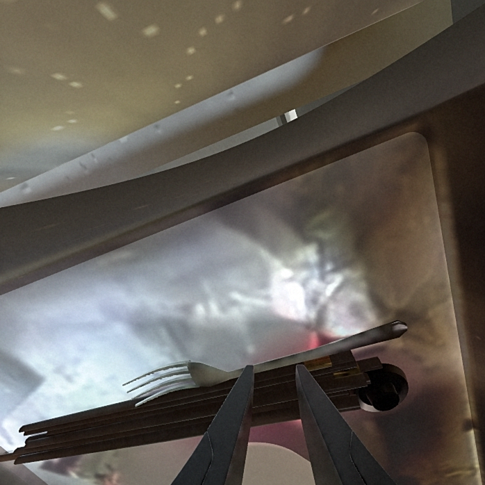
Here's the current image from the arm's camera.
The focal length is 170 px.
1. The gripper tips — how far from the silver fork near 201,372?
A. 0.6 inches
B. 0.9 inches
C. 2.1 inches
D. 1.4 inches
C
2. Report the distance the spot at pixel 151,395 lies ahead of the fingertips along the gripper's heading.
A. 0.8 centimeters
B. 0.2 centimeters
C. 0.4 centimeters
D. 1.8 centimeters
D
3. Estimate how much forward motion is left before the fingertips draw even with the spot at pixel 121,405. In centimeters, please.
1.6 centimeters
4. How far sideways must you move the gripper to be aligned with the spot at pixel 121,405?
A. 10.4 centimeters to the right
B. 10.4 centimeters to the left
B
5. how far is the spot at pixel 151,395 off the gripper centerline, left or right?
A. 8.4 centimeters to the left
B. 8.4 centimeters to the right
A
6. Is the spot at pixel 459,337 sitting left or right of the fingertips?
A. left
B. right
B
